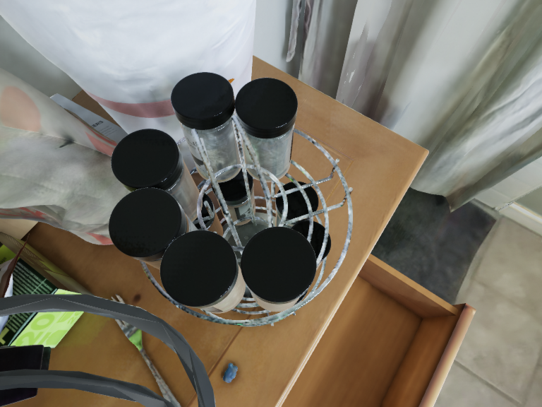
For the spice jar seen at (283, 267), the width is 4.5 cm.
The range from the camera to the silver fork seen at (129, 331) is 40.1 cm.
